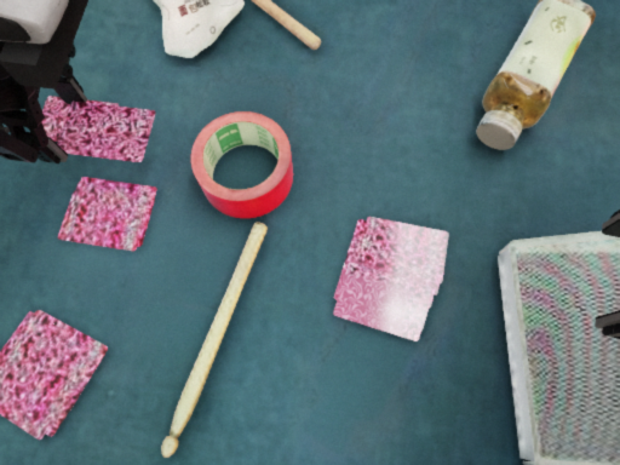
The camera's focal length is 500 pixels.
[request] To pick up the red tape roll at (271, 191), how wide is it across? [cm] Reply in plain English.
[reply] 10.0 centimeters
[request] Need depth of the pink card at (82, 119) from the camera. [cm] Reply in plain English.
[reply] Close to 48.7 centimeters.
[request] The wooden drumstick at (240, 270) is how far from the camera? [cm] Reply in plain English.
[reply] The wooden drumstick at (240, 270) sits about 49.6 centimeters away.
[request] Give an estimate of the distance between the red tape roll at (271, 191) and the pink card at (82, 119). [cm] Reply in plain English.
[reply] My estimate is 19.6 centimeters.
